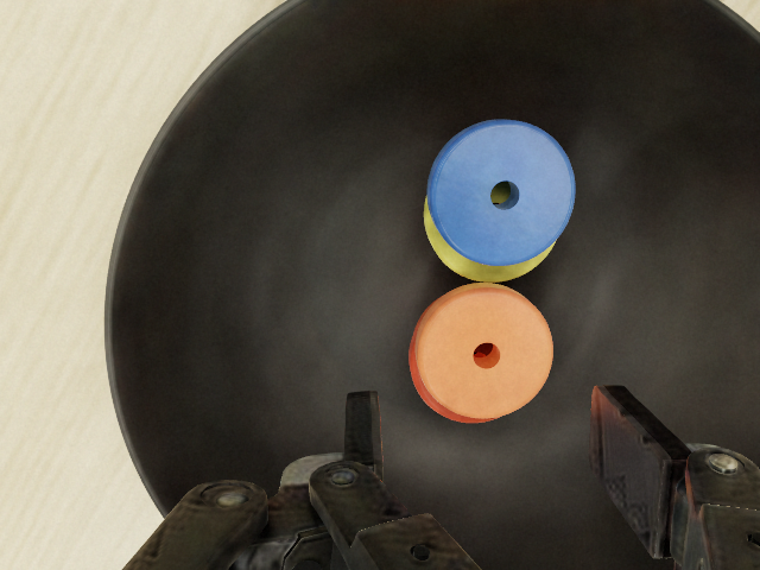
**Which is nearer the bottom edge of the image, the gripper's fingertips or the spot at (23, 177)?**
the gripper's fingertips

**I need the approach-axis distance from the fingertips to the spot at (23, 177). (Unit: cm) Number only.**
5.7

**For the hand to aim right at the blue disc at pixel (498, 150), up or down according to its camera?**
up

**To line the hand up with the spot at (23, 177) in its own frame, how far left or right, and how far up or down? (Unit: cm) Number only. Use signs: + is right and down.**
-12.7, -5.3

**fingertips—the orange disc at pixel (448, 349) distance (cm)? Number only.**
2.5

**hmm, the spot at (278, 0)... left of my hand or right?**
left

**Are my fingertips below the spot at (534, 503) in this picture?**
no

